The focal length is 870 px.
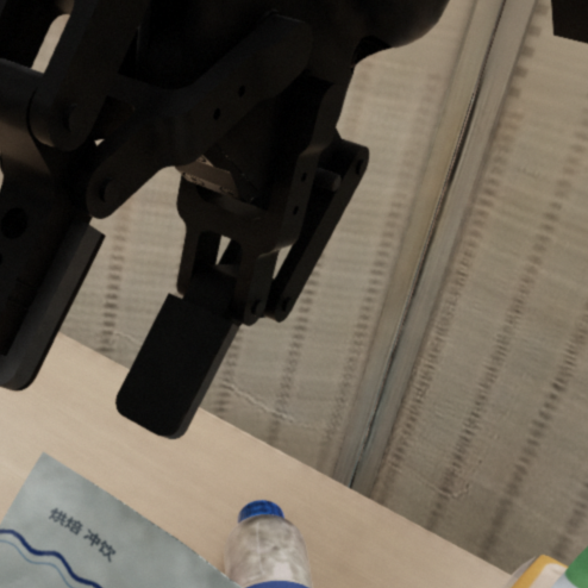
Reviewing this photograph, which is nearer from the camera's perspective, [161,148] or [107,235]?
[161,148]

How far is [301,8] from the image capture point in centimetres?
21.3

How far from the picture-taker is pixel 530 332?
829mm

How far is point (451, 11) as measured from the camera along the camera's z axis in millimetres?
814

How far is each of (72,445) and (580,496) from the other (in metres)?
0.477

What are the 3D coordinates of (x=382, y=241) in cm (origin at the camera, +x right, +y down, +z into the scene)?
(8.6, -5.0, 88.3)

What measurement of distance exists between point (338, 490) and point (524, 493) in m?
0.292

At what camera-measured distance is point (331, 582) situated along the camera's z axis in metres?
0.533

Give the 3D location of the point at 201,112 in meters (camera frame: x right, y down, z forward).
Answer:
(-0.019, -0.036, 0.182)

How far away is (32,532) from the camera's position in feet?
0.996

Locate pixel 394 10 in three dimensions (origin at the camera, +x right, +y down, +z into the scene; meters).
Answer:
(0.023, -0.067, 0.220)

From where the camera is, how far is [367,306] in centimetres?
90.6

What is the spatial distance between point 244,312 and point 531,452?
0.657 metres

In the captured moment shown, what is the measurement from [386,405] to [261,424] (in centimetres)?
13.6

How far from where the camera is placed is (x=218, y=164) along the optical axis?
0.681 feet

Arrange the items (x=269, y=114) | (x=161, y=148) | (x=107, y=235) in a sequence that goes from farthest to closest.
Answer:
(x=107, y=235) > (x=269, y=114) > (x=161, y=148)

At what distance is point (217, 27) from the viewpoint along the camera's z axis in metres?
0.187

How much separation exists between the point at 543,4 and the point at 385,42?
605mm

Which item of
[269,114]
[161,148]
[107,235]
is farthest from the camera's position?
[107,235]

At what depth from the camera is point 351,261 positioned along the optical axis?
88.4 cm

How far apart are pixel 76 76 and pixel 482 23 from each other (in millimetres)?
719
